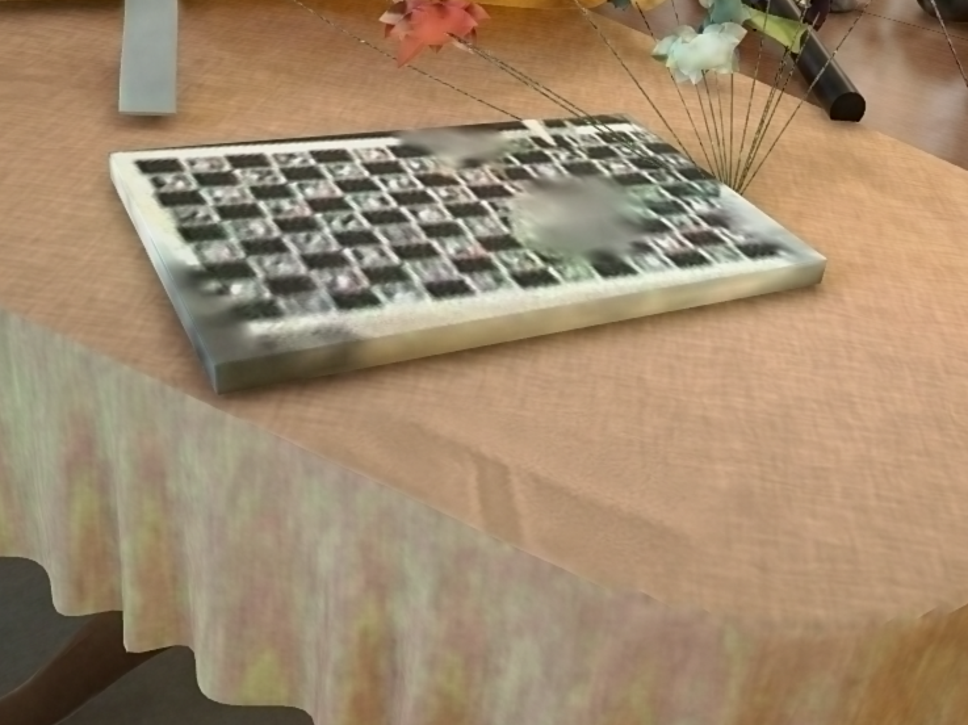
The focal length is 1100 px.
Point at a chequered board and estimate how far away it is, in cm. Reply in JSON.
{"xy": [608, 226], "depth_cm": 53.4}
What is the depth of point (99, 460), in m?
0.45
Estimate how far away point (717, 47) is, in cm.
58.9
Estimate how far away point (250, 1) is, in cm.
78.5
